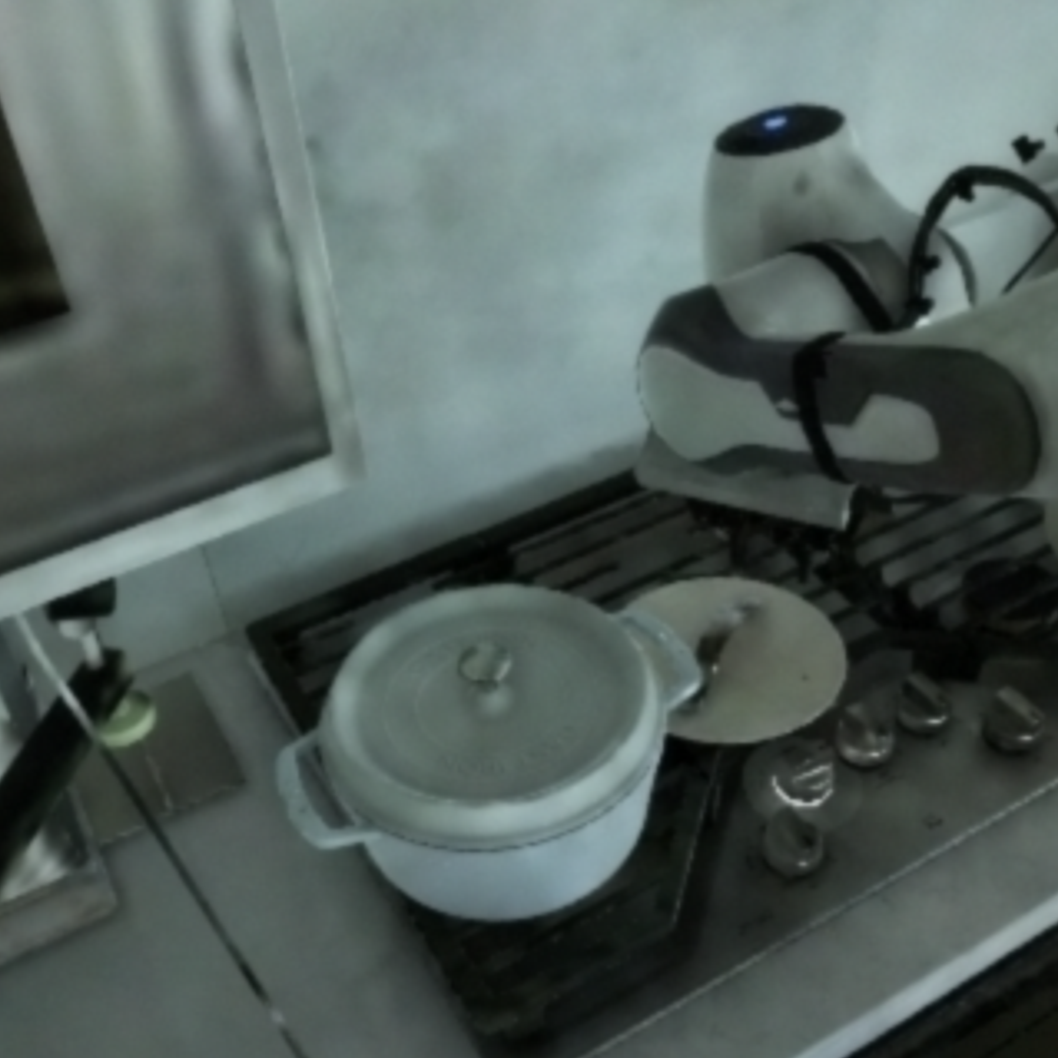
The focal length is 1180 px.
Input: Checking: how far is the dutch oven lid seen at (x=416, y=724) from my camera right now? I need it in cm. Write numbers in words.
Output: eighty-one centimetres
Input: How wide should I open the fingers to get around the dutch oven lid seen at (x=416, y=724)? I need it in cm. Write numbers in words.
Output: twenty-three centimetres
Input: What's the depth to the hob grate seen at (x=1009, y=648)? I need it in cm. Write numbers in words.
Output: ninety-seven centimetres
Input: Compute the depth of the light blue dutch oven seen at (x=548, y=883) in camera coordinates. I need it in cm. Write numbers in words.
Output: seventy-eight centimetres
